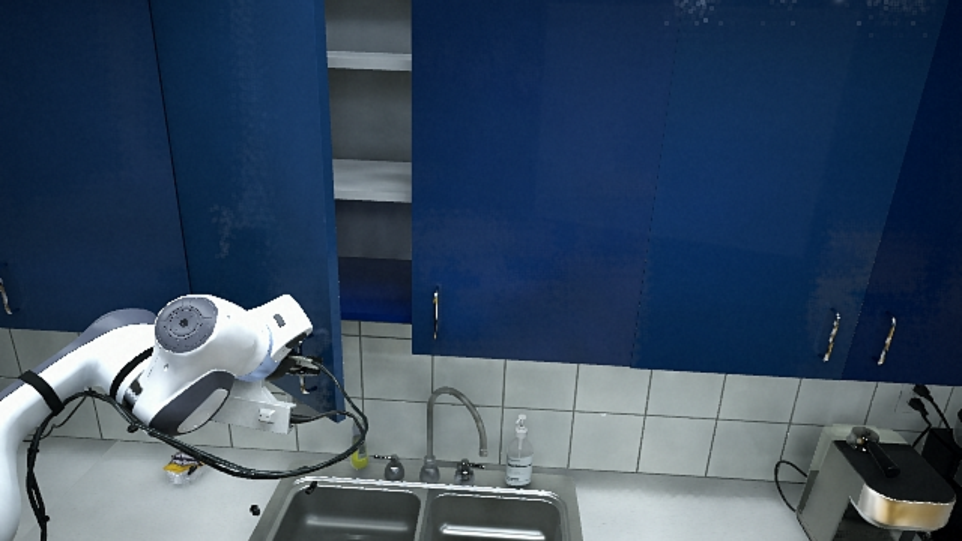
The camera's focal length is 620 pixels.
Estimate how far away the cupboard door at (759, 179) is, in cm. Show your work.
Physical span ≈ 42.7 cm
Endpoints: (659, 165), (891, 199)
Apparent span = √((891 - 659)² + (199 - 165)²) = 234 px
Distance = focal length · physical span / apparent span = 620 · 42.7 / 234 = 113.1 cm
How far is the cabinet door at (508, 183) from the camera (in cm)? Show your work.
Physical span ≈ 45.5 cm
Endpoints: (412, 183), (656, 183)
Apparent span = 656 - 412 = 244 px
Distance = focal length · physical span / apparent span = 620 · 45.5 / 244 = 115.6 cm
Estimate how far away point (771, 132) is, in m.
1.096
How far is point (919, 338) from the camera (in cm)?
122.3
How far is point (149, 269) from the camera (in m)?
1.256
